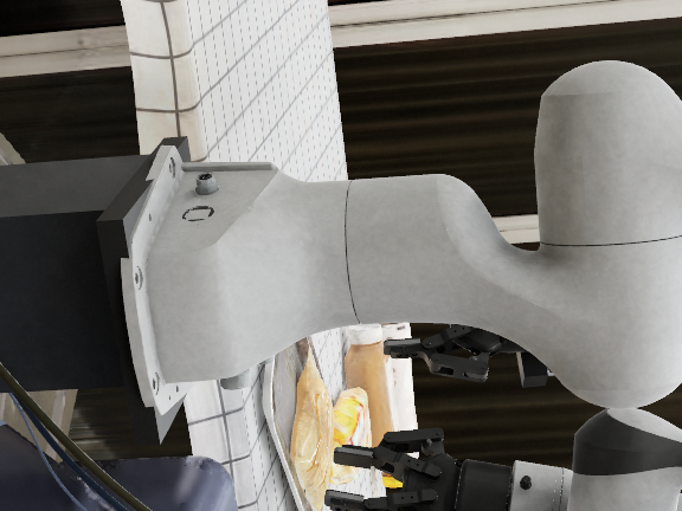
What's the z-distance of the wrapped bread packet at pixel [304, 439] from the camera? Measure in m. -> 1.76 m
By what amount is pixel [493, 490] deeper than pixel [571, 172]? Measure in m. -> 0.40 m
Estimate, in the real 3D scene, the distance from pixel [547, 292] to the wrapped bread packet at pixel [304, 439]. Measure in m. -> 0.55 m
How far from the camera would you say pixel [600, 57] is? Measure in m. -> 2.56 m
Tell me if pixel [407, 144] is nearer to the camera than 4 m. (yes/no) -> yes
